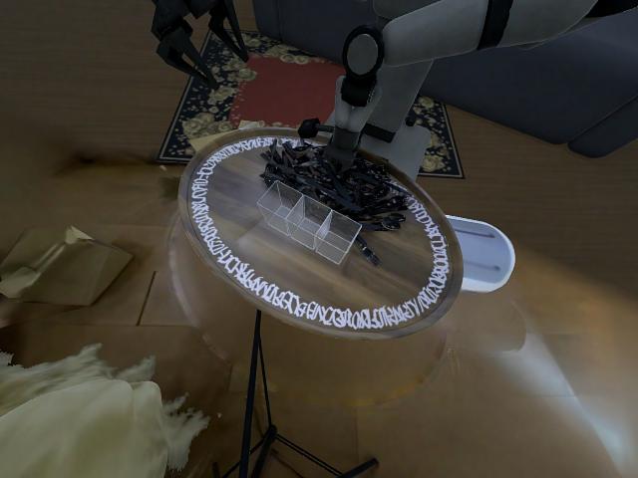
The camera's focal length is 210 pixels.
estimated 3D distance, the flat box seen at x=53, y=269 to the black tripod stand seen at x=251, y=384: 74.7 centimetres
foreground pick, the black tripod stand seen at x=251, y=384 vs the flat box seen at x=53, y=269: the black tripod stand
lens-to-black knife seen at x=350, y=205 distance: 52.2 centimetres
